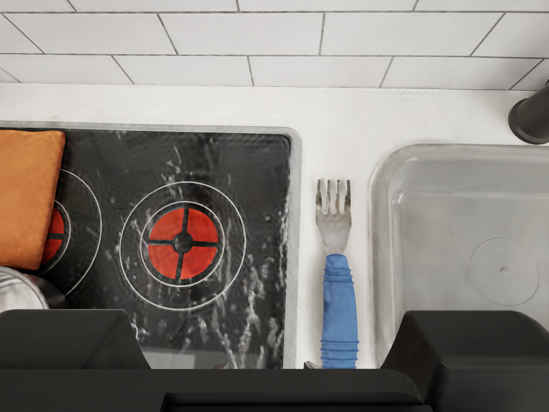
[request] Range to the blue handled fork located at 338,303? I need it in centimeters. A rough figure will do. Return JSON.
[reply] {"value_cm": 20}
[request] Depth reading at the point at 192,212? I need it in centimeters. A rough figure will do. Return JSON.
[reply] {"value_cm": 24}
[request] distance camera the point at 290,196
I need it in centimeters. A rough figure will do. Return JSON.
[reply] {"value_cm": 23}
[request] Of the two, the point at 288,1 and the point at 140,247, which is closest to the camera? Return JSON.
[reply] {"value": "point at 288,1"}
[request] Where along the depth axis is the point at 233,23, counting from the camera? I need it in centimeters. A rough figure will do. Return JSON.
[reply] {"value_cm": 20}
